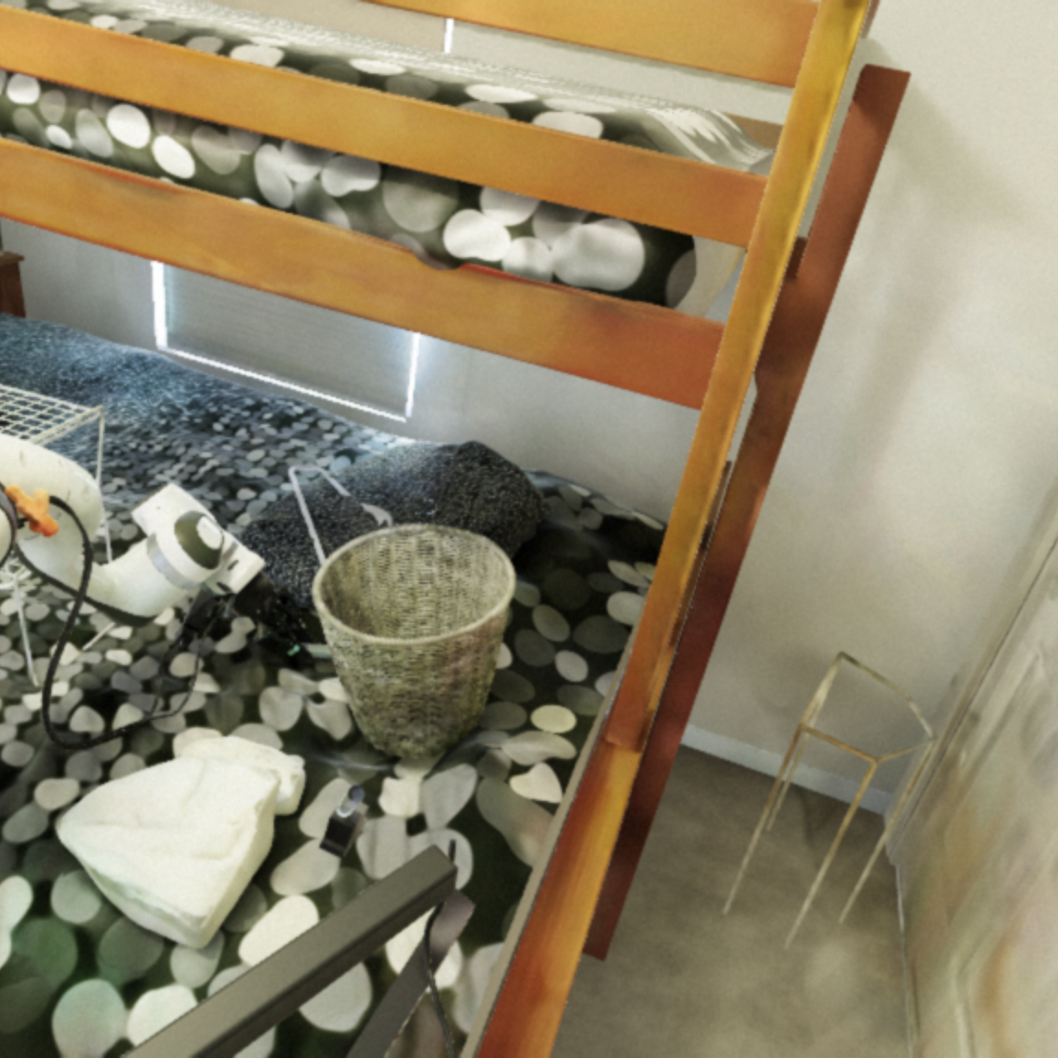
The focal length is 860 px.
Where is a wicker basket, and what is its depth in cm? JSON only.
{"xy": [412, 689], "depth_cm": 114.7}
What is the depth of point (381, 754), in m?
1.294
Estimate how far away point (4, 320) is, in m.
2.397
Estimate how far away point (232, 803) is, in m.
1.019
